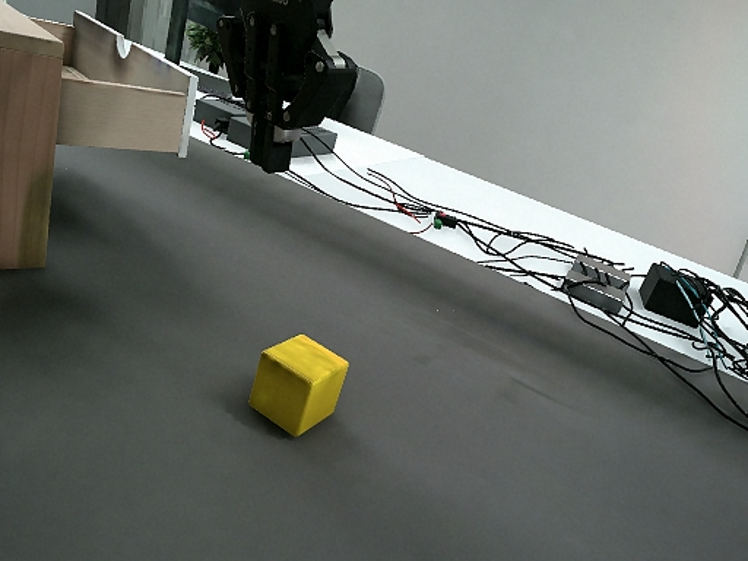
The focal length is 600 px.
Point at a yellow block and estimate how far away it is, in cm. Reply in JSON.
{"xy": [298, 364], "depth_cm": 44.2}
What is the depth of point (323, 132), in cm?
131.9
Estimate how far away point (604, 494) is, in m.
0.494
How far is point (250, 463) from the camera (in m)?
0.409
